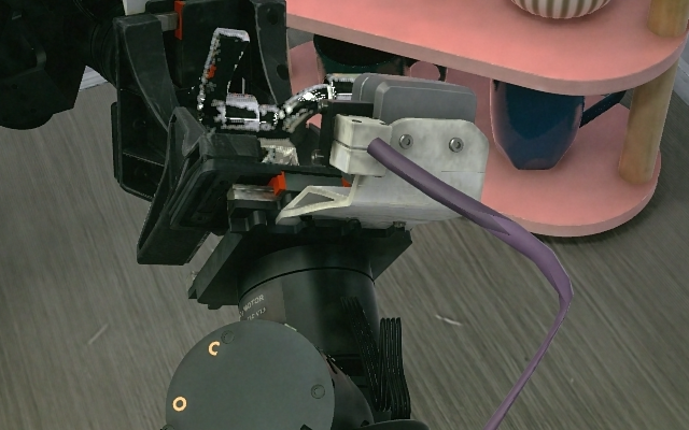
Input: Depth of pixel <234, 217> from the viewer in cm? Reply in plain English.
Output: It's 40.6 centimeters away.
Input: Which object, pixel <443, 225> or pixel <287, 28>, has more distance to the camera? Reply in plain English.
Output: pixel <287, 28>
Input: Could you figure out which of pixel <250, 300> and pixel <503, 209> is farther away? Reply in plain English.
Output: Farther: pixel <503, 209>
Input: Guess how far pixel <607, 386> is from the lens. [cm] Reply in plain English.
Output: I'd estimate 84.0 centimeters.
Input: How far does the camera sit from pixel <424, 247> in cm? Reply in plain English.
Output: The camera is 94.7 centimeters from pixel <424, 247>.
